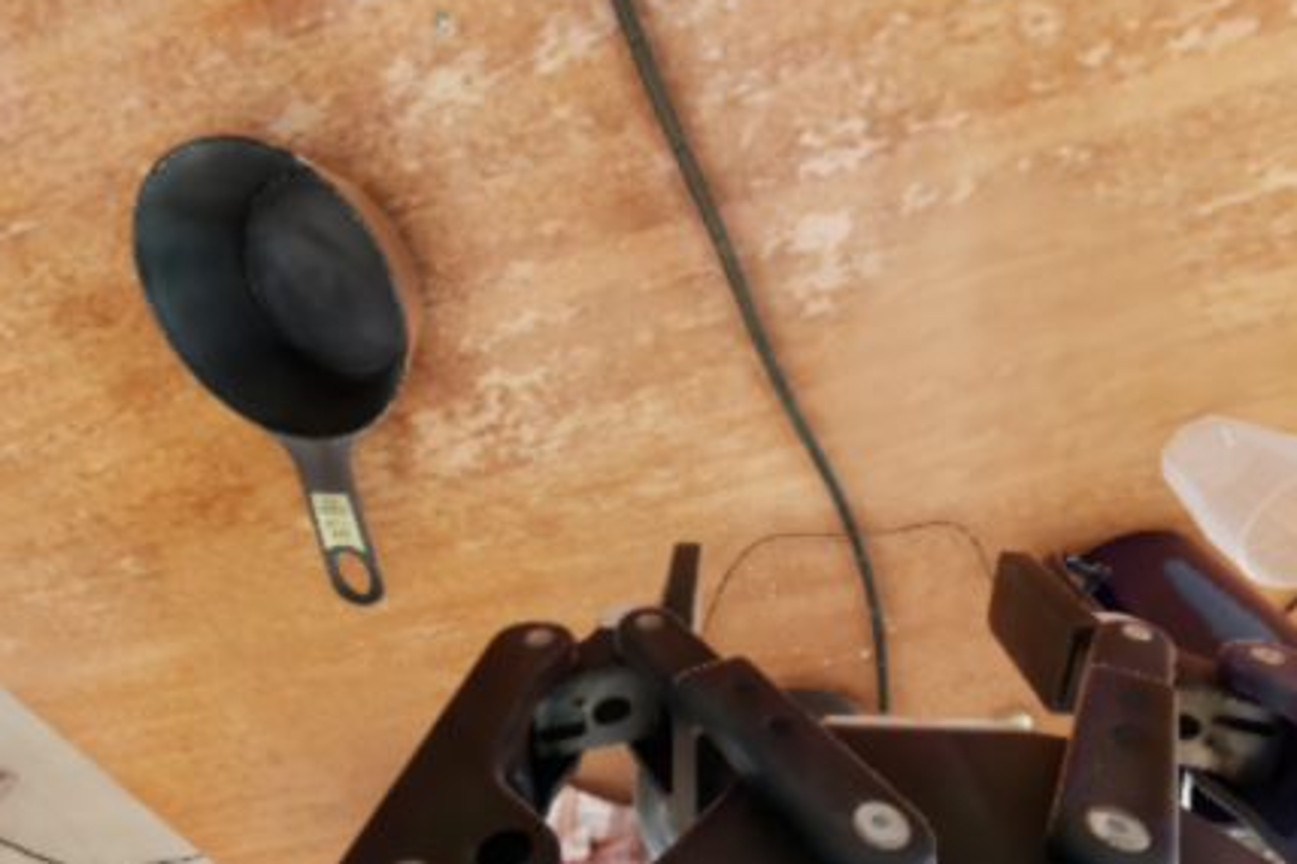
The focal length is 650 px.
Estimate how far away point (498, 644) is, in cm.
10.8
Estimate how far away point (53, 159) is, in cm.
22.0
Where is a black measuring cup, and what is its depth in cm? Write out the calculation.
Pixel: (262, 268)
Endpoints: (227, 407), (416, 278)
Apparent span = sqrt((416 - 227)^2 + (407 - 278)^2) = 229 px
Real span: about 7.9 cm
Depth = focal length * real span / apparent span = 650 * 7.9 / 229 = 22.4 cm
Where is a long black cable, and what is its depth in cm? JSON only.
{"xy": [643, 59], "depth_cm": 19.6}
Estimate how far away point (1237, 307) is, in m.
0.25
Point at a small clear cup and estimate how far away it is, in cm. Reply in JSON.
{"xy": [1295, 498], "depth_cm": 25.4}
